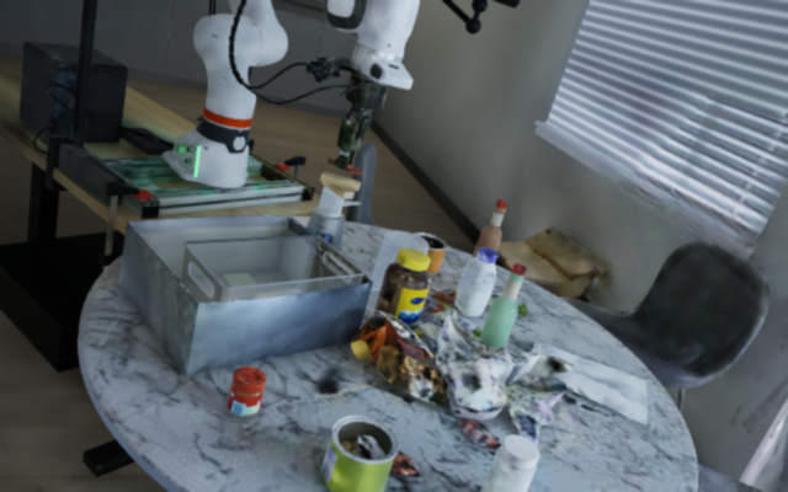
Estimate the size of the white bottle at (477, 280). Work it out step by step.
Physical size ≈ 11.6 cm
Edges: (466, 315), (484, 262)
Apparent size = √((484 - 466)² + (315 - 262)²) = 56 px
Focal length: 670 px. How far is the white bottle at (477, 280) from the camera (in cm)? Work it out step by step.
Depth = focal length × physical size / apparent size = 670 × 11.6 / 56 = 138.8 cm
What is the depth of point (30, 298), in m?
1.889
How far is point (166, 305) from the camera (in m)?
0.970
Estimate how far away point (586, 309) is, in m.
2.306
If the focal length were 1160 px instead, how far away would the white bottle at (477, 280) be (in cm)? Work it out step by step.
Depth = focal length × physical size / apparent size = 1160 × 11.6 / 56 = 240.3 cm
